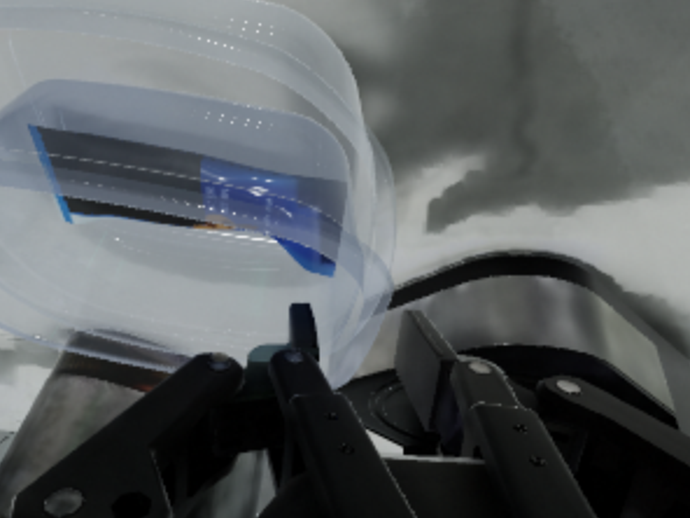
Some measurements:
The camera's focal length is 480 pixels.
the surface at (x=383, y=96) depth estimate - 16.5 cm.
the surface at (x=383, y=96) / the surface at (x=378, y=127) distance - 1.2 cm.
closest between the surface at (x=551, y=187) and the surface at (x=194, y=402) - The surface at (x=194, y=402).
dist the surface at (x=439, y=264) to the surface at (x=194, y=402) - 16.2 cm.
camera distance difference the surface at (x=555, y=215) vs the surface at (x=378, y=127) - 3.1 cm.
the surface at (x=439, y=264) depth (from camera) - 23.7 cm.
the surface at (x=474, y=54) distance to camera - 15.2 cm.
